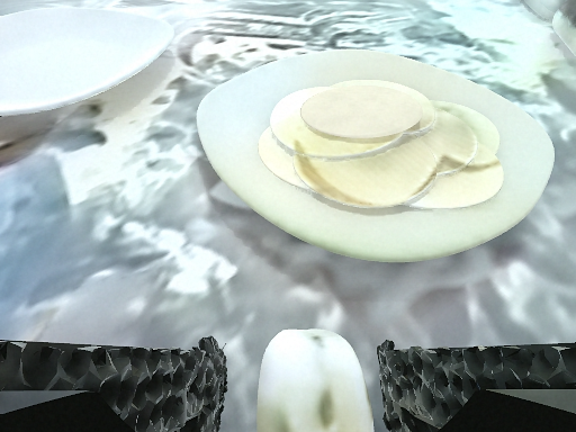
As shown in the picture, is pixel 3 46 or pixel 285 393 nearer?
pixel 285 393

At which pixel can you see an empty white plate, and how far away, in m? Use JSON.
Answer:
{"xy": [45, 73], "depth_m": 0.229}

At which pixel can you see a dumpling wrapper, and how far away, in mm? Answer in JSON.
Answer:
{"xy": [365, 114], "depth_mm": 173}

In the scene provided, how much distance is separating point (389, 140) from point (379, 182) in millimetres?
30

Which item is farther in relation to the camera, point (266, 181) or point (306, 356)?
point (266, 181)

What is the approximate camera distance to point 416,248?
115mm

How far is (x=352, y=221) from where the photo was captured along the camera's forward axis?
132 millimetres

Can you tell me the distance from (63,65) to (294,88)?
19.0cm

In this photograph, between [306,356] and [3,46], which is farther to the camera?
[3,46]

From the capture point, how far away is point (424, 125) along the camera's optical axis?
175mm

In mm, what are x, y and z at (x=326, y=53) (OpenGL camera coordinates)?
(31, 129, -233)

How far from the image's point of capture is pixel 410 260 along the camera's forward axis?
0.111m

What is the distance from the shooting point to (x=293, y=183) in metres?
0.148

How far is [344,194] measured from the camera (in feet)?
0.463

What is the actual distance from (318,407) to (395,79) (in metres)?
0.224

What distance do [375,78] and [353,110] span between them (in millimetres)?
69

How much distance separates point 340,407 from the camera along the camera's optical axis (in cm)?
7.9

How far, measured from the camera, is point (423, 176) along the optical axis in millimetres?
148

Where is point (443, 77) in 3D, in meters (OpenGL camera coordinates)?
(0.112, 0.100, -0.212)
